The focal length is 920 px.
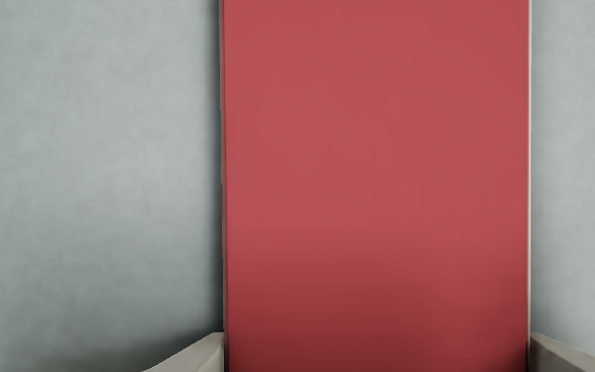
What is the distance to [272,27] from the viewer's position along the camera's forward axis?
15.2cm

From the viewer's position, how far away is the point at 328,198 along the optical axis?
15.3cm

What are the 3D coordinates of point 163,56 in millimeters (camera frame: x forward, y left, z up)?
(176, 26, 25)

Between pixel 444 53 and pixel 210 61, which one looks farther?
pixel 210 61

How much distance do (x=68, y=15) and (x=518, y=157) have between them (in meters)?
0.088

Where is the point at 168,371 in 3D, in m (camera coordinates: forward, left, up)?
(0.131, 0.018, -0.026)

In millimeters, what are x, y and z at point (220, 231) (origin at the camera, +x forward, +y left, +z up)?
(178, 15, -9)

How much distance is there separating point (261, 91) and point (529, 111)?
4.5 centimetres

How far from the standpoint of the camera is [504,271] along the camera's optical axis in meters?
0.153

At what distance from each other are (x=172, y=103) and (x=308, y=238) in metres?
0.042

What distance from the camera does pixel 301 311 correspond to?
0.507 feet

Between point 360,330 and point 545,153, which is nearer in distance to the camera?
point 360,330

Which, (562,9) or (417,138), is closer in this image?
(417,138)

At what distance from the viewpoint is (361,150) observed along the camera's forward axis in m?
0.153

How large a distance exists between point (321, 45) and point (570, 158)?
0.057m

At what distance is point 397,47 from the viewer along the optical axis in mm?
152

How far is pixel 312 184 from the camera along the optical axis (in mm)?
153

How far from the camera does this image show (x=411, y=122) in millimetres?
152

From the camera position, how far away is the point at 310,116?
153mm

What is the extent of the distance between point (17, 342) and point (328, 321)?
0.214ft

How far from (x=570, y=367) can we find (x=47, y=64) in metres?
0.109
